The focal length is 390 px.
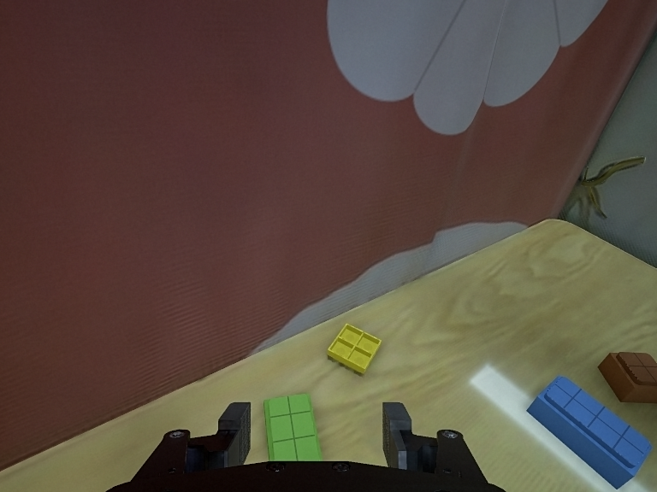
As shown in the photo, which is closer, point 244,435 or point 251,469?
point 251,469

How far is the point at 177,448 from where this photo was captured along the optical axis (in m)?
0.11

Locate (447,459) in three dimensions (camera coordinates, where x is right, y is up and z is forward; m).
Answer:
(0.033, -0.059, 0.108)

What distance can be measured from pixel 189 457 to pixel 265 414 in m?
0.14

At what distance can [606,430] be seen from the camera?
0.825 feet

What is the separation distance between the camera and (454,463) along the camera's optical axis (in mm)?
106

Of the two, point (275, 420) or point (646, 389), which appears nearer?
point (275, 420)

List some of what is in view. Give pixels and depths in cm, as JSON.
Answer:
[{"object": "green long plate", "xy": [286, 418], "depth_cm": 25.1}, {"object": "brown square brick", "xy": [628, 385], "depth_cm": 29.1}, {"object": "long blue brick", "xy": [628, 448], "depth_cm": 24.4}, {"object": "yellow square plate", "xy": [350, 339], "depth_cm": 31.3}]

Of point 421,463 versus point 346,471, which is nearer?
point 346,471

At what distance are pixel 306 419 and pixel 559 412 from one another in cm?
17.0

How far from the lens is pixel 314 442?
24.1cm

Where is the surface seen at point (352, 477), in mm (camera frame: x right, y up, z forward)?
(6, -55, 93)

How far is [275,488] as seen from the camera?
3.47 inches

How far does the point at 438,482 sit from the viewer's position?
0.297ft

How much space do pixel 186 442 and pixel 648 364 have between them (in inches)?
13.38

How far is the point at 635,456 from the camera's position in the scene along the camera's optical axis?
24.0cm

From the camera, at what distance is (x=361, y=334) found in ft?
1.02
